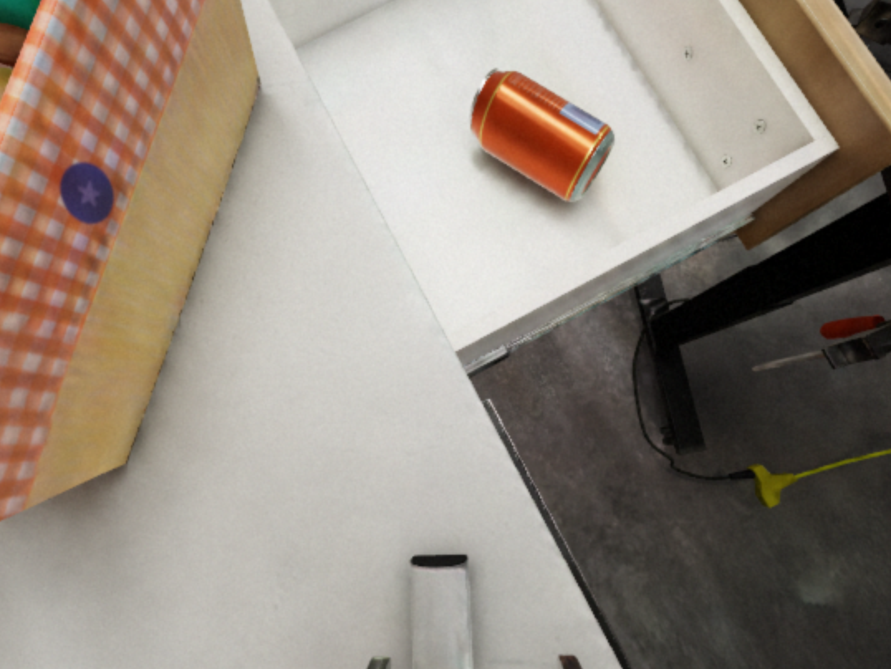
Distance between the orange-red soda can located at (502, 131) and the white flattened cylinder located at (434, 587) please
34.8 cm

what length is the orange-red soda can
12.5 cm

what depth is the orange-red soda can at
32.6 cm

